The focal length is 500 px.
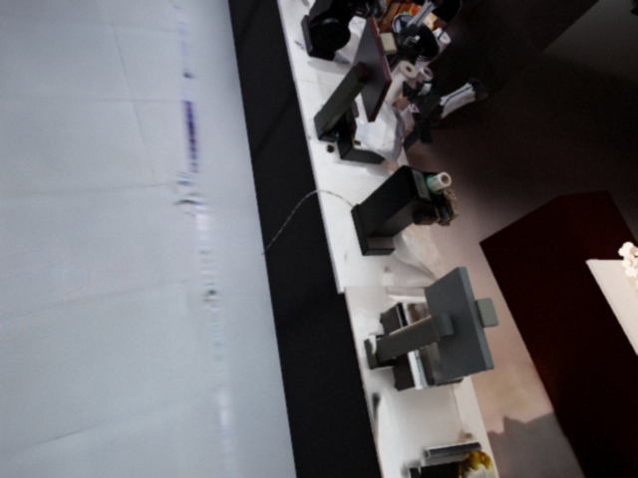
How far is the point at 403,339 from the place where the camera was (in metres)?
1.868

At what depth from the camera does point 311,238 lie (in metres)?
2.455

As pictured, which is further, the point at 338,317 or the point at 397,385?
the point at 338,317

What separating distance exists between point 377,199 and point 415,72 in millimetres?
899

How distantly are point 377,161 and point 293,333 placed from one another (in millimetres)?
989

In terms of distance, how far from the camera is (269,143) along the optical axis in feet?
9.730

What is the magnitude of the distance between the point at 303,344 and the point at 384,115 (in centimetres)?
123.6

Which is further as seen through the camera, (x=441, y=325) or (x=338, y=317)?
(x=338, y=317)

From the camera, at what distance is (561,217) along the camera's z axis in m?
3.313

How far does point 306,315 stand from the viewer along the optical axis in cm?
247.4

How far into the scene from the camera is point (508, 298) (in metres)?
3.736

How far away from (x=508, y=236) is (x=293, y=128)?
6.313 ft

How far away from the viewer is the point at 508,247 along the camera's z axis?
145.10 inches

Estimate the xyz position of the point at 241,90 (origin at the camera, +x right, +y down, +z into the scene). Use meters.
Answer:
(-0.535, -1.032, 3.436)

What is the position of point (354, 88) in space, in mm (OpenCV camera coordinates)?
(155, -660, 2169)

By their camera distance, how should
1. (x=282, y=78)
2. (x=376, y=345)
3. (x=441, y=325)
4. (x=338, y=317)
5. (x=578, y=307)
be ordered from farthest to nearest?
1. (x=578, y=307)
2. (x=282, y=78)
3. (x=338, y=317)
4. (x=376, y=345)
5. (x=441, y=325)

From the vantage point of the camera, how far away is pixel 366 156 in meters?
2.477
